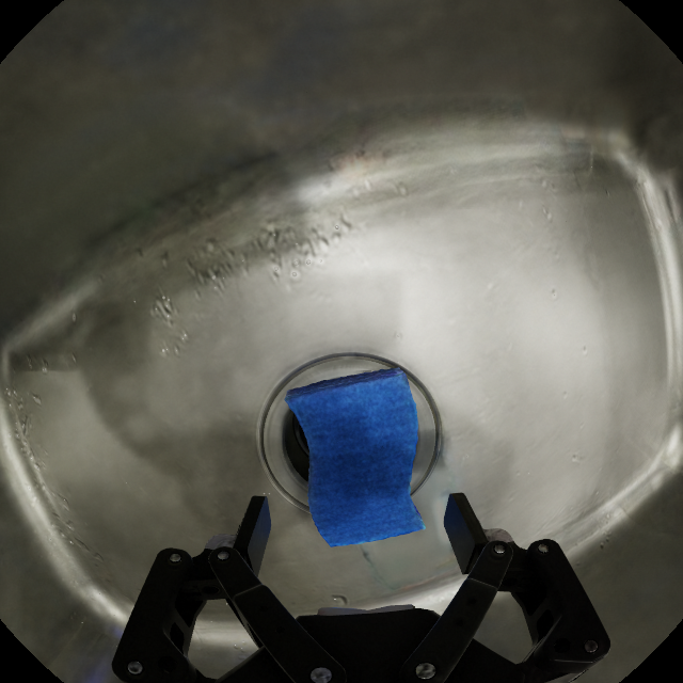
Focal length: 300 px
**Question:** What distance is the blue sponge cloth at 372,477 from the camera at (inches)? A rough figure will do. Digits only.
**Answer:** 7

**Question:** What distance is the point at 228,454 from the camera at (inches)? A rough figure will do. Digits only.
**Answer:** 7

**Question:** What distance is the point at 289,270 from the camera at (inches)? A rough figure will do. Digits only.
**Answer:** 7

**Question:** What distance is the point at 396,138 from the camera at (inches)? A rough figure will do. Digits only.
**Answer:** 6

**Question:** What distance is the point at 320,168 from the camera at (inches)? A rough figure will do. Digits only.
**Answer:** 6

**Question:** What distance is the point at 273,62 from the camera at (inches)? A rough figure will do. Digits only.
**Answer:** 3

